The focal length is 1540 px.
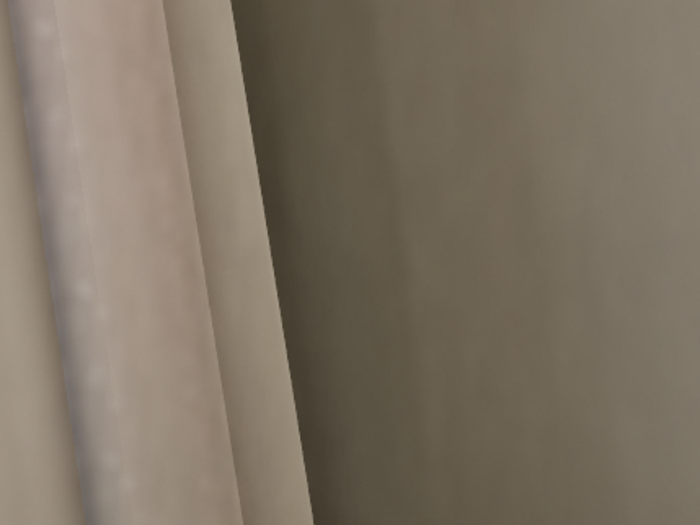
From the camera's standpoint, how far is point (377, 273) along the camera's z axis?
0.285ft

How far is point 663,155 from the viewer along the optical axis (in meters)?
0.068

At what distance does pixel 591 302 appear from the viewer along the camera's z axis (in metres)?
0.072

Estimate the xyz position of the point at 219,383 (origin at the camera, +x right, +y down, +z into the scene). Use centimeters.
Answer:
(-0.5, 0.5, 6.2)

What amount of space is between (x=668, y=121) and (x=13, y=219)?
2.8 centimetres

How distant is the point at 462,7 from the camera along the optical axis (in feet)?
0.255

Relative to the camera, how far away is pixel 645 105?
2.69 inches

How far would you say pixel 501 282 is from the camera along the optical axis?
0.077m

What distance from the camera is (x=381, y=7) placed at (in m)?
0.084

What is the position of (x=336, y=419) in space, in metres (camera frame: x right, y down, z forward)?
(-0.001, 0.009, 0.093)

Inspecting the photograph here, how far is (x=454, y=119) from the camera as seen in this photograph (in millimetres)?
79

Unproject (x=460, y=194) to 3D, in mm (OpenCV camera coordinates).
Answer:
(6, -3, 79)

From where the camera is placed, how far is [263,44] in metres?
0.097

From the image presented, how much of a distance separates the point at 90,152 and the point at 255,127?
41 mm

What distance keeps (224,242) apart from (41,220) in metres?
0.010

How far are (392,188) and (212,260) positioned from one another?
0.020m
